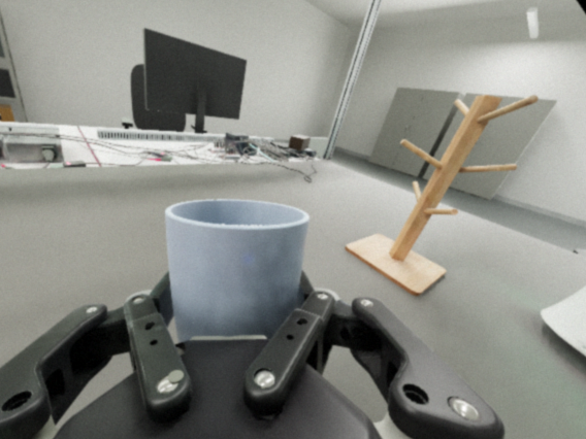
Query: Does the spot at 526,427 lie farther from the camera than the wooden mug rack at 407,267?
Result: No
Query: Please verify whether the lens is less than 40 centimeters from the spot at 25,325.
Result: Yes
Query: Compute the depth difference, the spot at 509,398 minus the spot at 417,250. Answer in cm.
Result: -30.6 centimeters
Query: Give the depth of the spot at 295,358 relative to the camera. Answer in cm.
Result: 7.3 centimeters
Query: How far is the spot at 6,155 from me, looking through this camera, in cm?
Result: 50.1 centimeters
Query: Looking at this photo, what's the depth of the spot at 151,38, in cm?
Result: 93.3 centimeters
